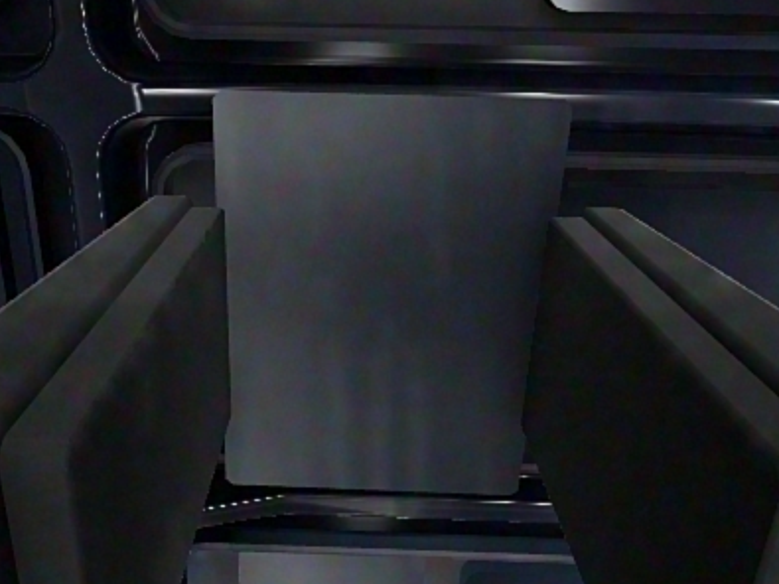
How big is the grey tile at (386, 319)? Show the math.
Physical size ≈ 4.1 cm
Endpoints: (382, 489), (392, 95)
Size in pixels = sqrt((392 - 382)^2 + (489 - 95)^2) = 394 px
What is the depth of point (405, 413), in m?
0.075
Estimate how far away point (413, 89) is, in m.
0.093
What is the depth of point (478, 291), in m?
0.069
